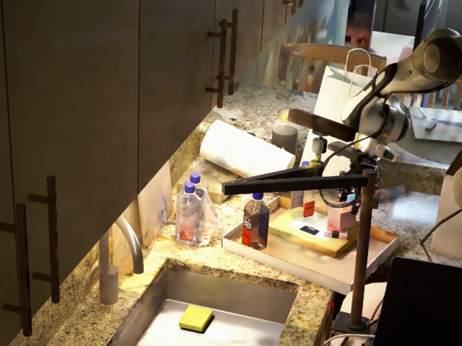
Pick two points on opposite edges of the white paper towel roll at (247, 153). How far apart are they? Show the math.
True size: about 13.1 cm
Edge pixels: (238, 174), (255, 137)
Size in the image = sqrt((255 - 238)^2 + (174 - 137)^2) = 41 px
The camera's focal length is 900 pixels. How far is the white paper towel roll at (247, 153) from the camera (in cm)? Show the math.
Depth = focal length * true size / size in the image = 900 * 13.1 / 41 = 287.6 cm
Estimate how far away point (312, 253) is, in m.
2.540
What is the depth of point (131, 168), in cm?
151.8
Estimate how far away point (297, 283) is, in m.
2.403
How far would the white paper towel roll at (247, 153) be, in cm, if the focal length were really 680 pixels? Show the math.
Depth = focal length * true size / size in the image = 680 * 13.1 / 41 = 217.3 cm
